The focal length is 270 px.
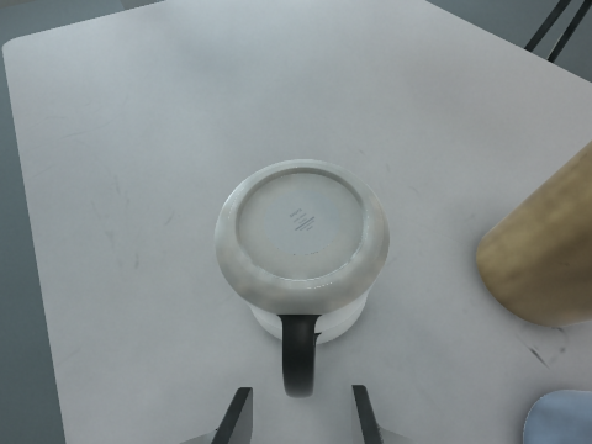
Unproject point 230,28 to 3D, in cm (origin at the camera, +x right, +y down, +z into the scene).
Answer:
(-9.6, -29.1, 42.0)

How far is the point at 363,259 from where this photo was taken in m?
0.116

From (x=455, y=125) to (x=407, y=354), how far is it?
246mm

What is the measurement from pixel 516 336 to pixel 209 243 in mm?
238

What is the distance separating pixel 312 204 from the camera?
136mm

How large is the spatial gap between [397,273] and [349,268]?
0.356ft

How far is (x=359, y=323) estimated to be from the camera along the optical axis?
188mm

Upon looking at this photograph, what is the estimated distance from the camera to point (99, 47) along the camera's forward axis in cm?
40.8

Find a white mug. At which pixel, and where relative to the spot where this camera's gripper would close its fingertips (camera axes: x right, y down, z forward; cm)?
[320, 271], offset (0.8, -6.0, -0.3)

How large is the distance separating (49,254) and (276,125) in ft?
0.758

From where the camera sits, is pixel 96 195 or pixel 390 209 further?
pixel 96 195

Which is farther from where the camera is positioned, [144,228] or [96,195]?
[96,195]

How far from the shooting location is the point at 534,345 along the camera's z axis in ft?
0.559

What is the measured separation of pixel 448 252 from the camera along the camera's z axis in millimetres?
210

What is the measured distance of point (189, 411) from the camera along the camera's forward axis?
0.172m

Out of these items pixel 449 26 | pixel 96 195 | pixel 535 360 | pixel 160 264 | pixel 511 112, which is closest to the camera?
pixel 535 360

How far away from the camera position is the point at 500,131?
275 mm

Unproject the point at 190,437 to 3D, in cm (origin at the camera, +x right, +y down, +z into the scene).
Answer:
(-6.0, 12.6, 16.5)
